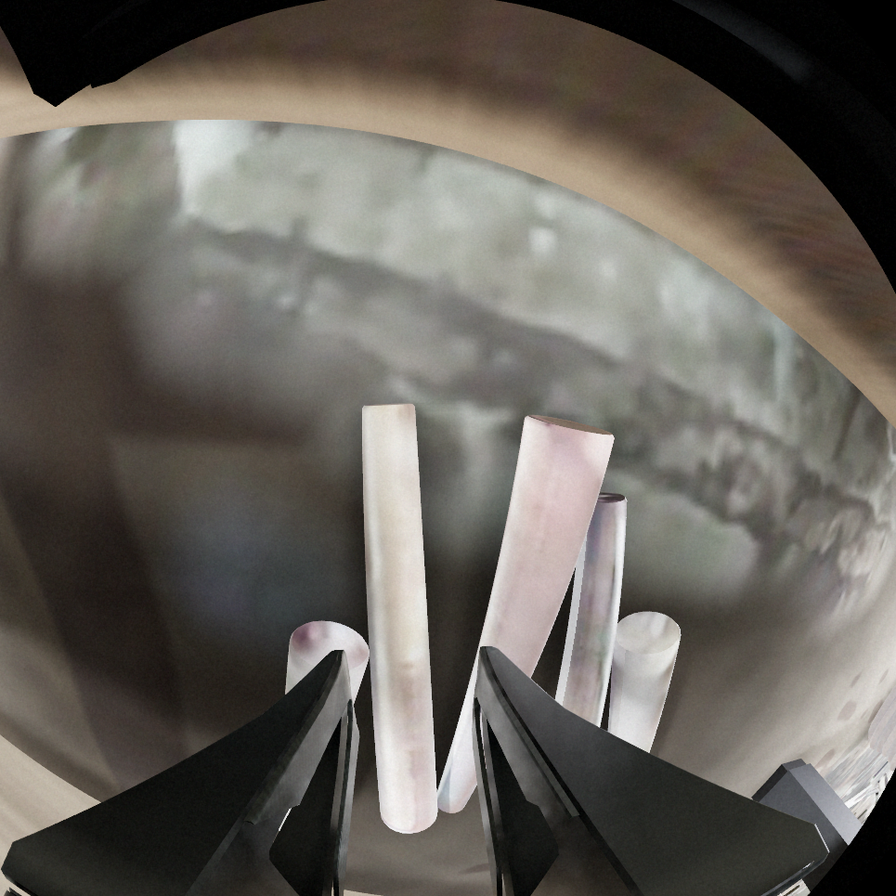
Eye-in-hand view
(1) What lateral offset separates the pale tapered rod @ (397, 631) from the gripper's fingertips? Measure in centimeters. Count left as positive.
Solution: +0.3
(2) How much more forward travel do the fingers need to be level with the pale pink tapered rod @ (517, 610)? Measure in centimeters.
Solution: 1.6
(3) What left/right and up/down correction puts the pale pink tapered rod @ (517, 610) dead ahead of the jaws? Measure in centimeters. Count left and down as positive.
Solution: (-2.8, -0.6)
